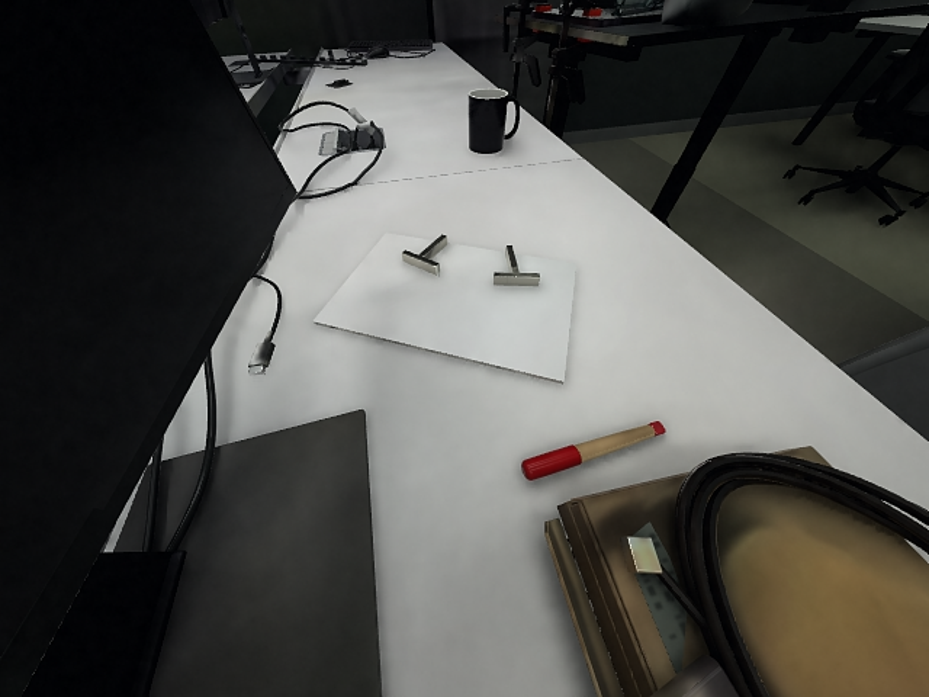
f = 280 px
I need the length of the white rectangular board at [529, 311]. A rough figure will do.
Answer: ~12 in.
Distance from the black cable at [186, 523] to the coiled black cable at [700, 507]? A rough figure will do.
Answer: ~14 in.
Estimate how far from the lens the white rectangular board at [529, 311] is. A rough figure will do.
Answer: ~13 in.
